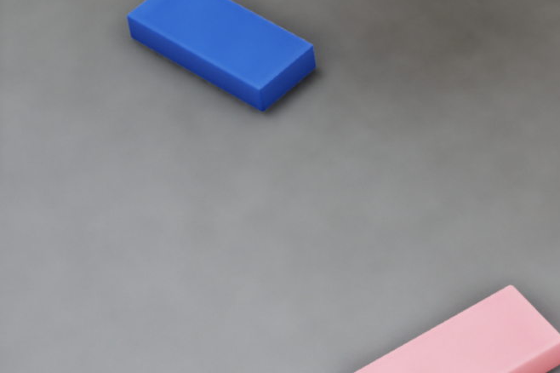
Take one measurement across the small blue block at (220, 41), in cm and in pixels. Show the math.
Physical size ~ 2.0 cm
Edges: (201, 77), (241, 5)
Apparent size = sqrt((241 - 201)**2 + (77 - 5)**2) = 82 px
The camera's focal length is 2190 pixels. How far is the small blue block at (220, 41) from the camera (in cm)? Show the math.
Distance = focal length * physical size / apparent size = 2190 * 2.0 / 82 = 53.4 cm
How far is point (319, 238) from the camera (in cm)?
47.5
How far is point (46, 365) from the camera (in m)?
0.455
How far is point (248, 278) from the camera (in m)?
0.468
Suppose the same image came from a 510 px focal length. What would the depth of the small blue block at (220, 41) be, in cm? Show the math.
Distance = focal length * physical size / apparent size = 510 * 2.0 / 82 = 12.4 cm
